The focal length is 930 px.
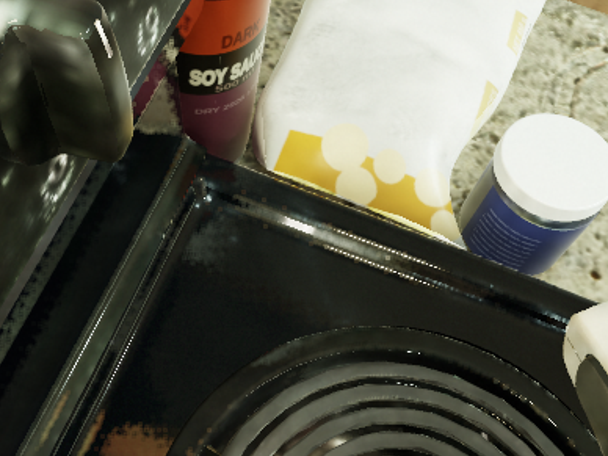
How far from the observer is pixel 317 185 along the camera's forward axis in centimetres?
51.6

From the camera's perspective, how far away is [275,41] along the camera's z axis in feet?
2.121

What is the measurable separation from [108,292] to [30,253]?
0.159 meters

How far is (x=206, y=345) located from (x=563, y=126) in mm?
239

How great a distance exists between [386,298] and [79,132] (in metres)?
0.269

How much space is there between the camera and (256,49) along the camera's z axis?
1.631ft

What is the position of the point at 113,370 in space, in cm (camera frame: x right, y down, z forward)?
(-9.2, 6.9, 44.6)

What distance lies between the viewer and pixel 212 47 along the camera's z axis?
470mm

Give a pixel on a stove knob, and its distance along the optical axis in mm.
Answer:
(69, 104), 245 mm

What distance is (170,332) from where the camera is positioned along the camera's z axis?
46.2 cm

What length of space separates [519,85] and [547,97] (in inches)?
0.82

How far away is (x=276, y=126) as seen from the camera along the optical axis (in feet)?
1.733

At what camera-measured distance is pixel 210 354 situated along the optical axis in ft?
1.510

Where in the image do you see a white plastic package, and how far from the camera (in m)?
(380, 77), 0.549 m

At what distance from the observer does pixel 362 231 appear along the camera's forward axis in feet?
1.646

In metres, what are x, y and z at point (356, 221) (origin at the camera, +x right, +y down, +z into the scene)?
(0.028, -0.003, 0.504)
